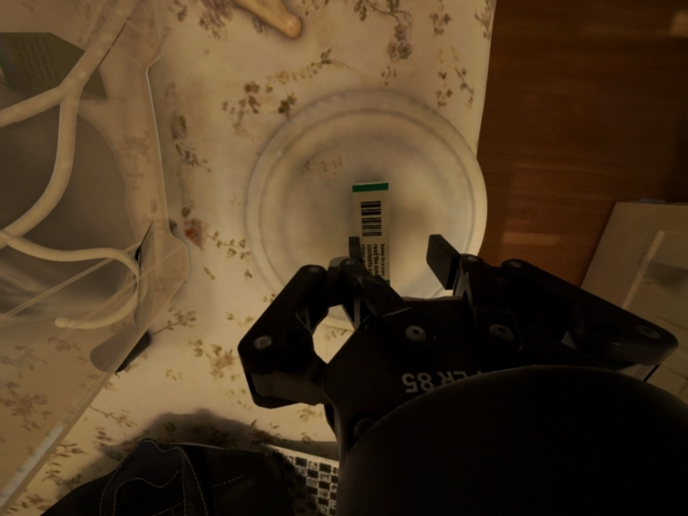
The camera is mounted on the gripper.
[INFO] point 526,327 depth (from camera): 8.3 centimetres
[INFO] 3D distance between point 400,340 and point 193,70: 30.1 centimetres
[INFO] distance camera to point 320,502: 39.5 centimetres
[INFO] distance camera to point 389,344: 7.7 centimetres
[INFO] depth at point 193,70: 22.6 centimetres
